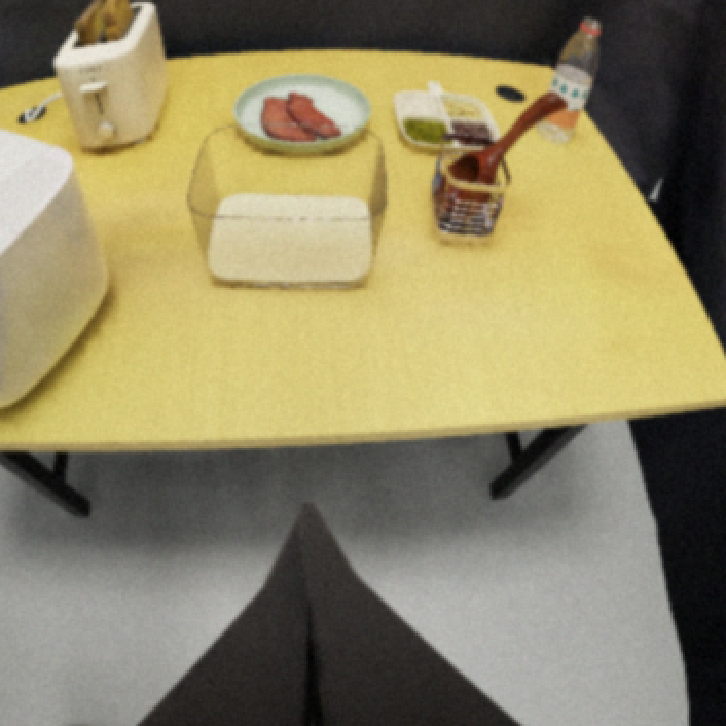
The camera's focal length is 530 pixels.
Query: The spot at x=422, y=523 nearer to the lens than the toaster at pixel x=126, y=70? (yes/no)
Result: No.
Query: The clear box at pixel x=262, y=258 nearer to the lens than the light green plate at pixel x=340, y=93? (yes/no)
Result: Yes.
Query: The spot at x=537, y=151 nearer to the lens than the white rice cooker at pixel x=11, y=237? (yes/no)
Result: No.
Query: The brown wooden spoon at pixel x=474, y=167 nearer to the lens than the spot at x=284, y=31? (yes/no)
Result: Yes.
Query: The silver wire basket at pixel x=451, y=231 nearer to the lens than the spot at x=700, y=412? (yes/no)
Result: Yes.
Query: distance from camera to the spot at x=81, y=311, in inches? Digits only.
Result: 18.9
